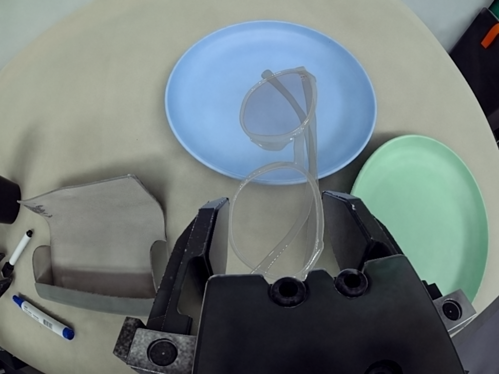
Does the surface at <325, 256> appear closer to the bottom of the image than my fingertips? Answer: Yes.
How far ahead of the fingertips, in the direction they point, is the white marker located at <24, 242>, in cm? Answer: 0.8 centimetres.
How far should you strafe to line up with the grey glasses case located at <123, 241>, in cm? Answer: 12.2 centimetres to the left.
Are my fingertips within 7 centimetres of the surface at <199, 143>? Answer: No.
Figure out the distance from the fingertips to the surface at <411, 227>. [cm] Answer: 14.1 centimetres.
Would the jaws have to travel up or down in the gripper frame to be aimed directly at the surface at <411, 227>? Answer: Down.
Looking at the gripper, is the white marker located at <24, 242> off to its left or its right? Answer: Left.
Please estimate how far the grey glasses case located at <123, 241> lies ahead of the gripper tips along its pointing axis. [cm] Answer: 2.4 centimetres.
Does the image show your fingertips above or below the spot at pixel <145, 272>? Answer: Above.
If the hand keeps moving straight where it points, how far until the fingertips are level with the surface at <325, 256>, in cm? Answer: 1.8 centimetres.
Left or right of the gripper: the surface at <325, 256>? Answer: Right.
